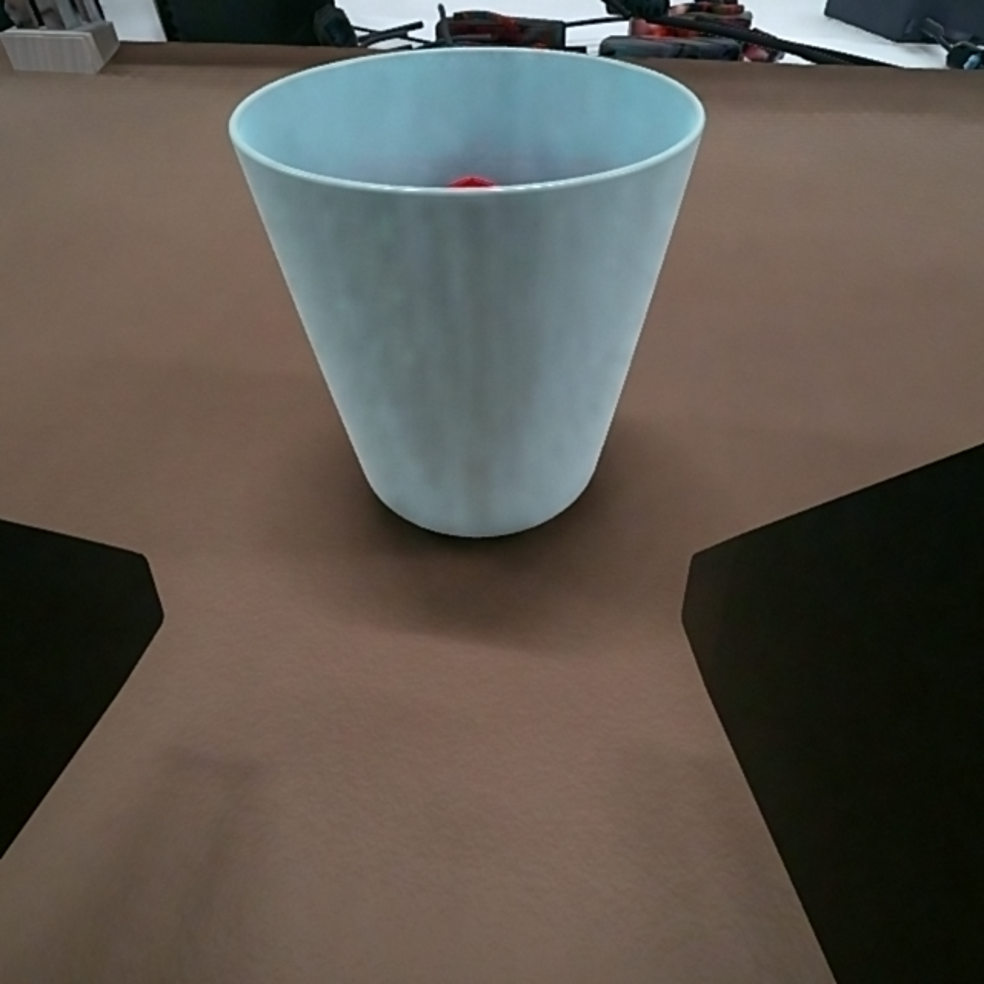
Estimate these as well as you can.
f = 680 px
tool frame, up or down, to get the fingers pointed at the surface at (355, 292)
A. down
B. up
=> B. up
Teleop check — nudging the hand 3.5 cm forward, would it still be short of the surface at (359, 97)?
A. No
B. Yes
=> B. Yes
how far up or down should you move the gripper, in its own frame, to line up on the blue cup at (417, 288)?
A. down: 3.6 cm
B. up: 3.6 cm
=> B. up: 3.6 cm
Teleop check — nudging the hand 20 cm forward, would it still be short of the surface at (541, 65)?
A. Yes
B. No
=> B. No
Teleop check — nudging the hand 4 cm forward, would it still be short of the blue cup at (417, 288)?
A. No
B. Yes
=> A. No
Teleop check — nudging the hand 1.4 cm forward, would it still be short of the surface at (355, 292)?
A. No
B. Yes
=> B. Yes
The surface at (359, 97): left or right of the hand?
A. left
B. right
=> A. left
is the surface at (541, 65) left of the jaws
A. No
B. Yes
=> A. No
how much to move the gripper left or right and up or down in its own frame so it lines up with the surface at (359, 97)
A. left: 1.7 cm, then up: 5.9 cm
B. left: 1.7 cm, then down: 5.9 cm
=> A. left: 1.7 cm, then up: 5.9 cm
